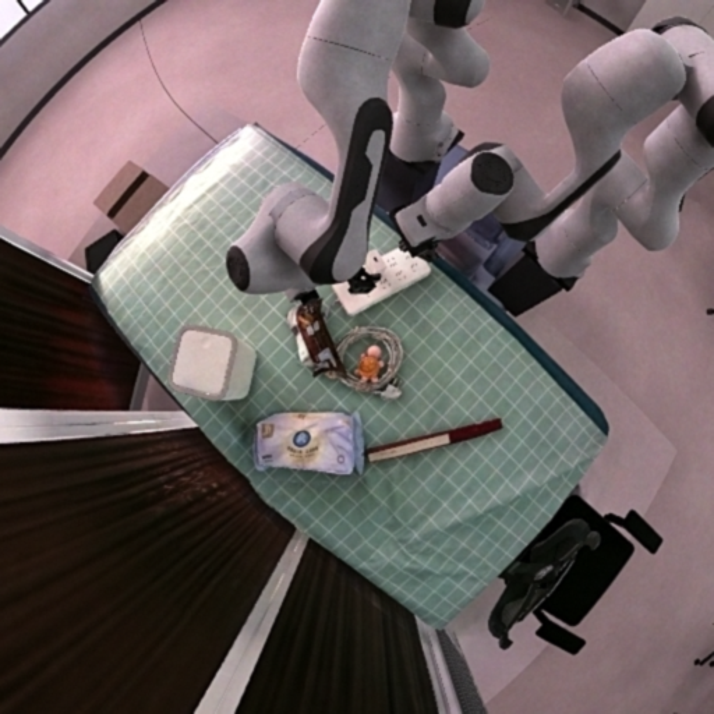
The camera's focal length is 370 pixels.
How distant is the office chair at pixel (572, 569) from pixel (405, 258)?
Around 1207 mm.
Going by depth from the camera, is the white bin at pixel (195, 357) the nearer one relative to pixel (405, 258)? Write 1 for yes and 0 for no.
1
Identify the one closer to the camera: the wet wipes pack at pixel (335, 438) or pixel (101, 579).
Should be pixel (101, 579).
